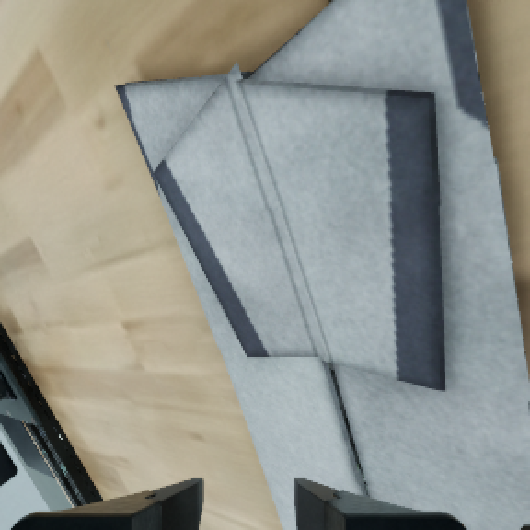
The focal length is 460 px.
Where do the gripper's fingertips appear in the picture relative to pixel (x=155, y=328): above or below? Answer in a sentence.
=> The gripper's fingertips appear below pixel (x=155, y=328) in the picture.
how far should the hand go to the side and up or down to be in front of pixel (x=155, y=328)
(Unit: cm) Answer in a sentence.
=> Translate 7.0 centimeters left and 3.5 centimeters up.
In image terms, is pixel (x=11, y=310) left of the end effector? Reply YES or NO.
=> YES
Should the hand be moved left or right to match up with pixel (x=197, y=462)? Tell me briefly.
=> My answer: left.
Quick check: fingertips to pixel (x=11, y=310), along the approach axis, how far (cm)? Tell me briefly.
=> 33.8 centimeters along the approach axis.
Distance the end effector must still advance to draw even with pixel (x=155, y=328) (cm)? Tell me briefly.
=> Still 14.6 centimeters.
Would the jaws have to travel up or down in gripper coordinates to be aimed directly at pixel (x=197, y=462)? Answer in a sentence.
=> Go down.
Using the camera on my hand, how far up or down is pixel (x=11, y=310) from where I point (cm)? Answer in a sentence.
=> You need 2.4 centimeters up.
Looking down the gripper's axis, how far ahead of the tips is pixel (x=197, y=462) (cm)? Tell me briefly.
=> About 19.3 centimeters, forward only.
